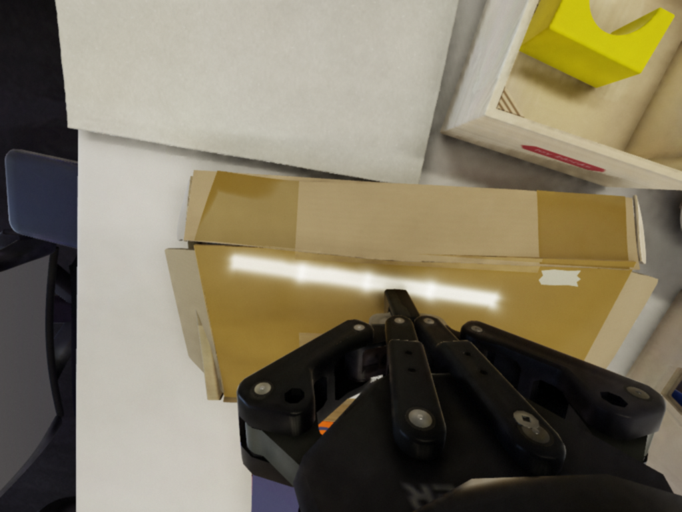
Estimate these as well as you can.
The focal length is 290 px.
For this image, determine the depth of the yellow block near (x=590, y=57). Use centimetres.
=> 16.2 centimetres.
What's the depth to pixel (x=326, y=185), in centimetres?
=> Close to 16.5 centimetres.
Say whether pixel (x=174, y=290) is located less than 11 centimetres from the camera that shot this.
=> No.
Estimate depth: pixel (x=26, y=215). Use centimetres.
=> 34.1 centimetres from the camera.
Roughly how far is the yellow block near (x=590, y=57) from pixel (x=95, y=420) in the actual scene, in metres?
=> It comes to 0.459 metres.
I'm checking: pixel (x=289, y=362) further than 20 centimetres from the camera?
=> No.
